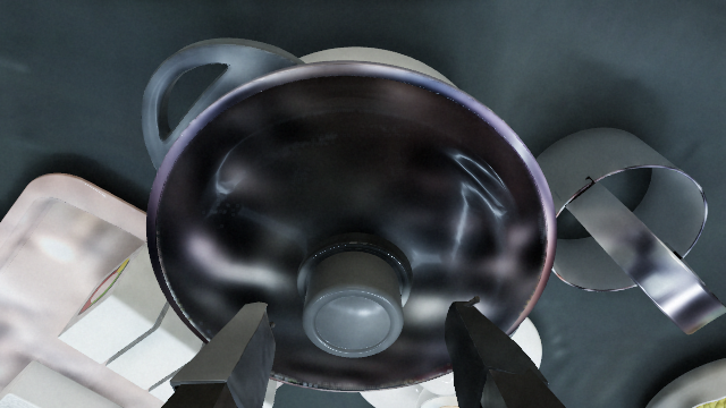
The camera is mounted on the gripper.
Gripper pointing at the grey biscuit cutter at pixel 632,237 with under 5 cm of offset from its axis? No
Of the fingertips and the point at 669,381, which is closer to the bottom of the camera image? The point at 669,381
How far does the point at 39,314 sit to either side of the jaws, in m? Left by 0.163 m
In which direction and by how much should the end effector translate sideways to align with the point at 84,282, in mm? Left by 134 mm
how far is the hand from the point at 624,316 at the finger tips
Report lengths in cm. Approximately 17.8 cm
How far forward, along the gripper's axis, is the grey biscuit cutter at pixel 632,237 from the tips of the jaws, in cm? Approximately 2.0 cm
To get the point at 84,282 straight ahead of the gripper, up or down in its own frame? Down
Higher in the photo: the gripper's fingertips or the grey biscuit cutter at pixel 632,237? The grey biscuit cutter at pixel 632,237
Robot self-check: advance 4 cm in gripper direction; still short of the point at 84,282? Yes
